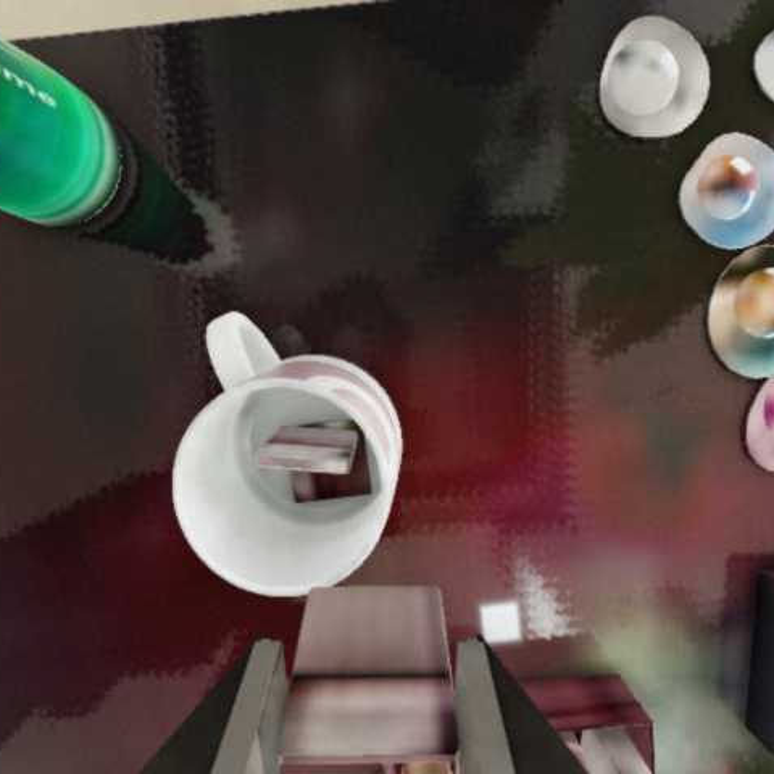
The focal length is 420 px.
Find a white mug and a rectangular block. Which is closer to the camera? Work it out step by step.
White mug: pixel (223, 476), depth ≈ 21.3 cm
Rectangular block: pixel (389, 644), depth ≈ 12.2 cm
Comparison: 12.2 < 21.3
Closer: rectangular block
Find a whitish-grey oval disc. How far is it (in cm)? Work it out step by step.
Location: (663, 62)
Edge pixels: (653, 16), (653, 138)
Size in pixels = 138 − 16 = 122 px
True size ≈ 6.3 cm
Depth = focal length × true size ÷ size in pixels = 420 × 6.3 ÷ 122 = 21.7 cm
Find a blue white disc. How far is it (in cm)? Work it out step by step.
Location: (721, 197)
Edge pixels: (703, 238), (768, 148)
Size in pixels = √((768 − 703)² + (238 − 148)²) = 111 px
True size ≈ 5.9 cm
Depth = focal length × true size ÷ size in pixels = 420 × 5.9 ÷ 111 = 22.3 cm
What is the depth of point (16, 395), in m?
0.246
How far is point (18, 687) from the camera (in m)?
0.263
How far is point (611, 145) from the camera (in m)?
0.236
